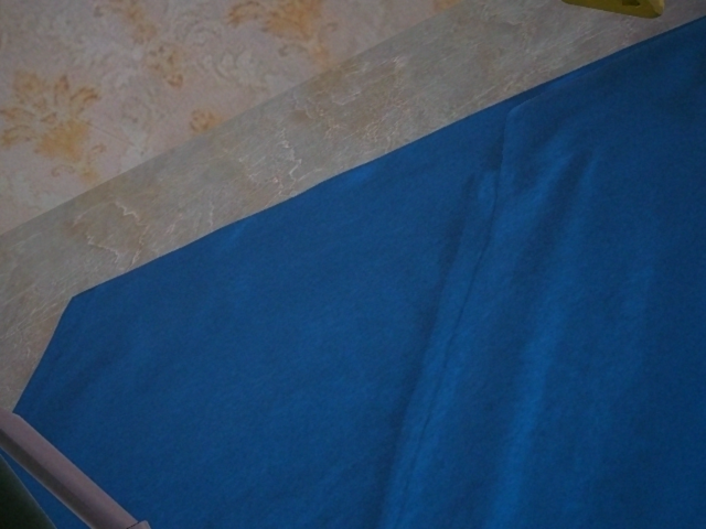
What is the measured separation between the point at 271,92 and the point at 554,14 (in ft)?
0.714

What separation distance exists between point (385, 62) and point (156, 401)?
0.268 m

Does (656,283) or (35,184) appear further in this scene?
(35,184)

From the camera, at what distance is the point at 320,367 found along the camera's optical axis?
0.797m

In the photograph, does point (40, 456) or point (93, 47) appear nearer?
point (40, 456)

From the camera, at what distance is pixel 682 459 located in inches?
24.10

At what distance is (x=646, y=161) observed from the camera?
2.586 ft

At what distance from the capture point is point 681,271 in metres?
0.701

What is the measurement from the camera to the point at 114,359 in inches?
35.99

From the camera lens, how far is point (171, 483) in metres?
0.784

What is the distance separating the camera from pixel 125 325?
3.085ft

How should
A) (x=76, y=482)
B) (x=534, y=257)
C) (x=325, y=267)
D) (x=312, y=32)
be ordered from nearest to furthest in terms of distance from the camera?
(x=76, y=482) → (x=534, y=257) → (x=325, y=267) → (x=312, y=32)

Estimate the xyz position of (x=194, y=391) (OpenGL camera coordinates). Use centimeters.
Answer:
(-5.7, -4.6, -84.1)

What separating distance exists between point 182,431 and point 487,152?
0.534 feet

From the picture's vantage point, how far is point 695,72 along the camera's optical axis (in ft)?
2.727

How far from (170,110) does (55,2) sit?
79mm

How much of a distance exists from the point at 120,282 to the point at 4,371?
63mm

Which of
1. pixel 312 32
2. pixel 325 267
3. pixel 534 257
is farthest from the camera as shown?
pixel 312 32

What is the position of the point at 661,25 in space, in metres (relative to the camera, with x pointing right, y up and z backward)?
(0.121, 0.093, -0.909)

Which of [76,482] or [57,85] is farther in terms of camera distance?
[57,85]

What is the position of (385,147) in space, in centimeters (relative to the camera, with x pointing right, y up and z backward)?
(1.4, 4.9, -96.6)

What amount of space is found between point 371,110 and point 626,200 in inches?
10.32

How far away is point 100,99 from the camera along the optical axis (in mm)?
1180
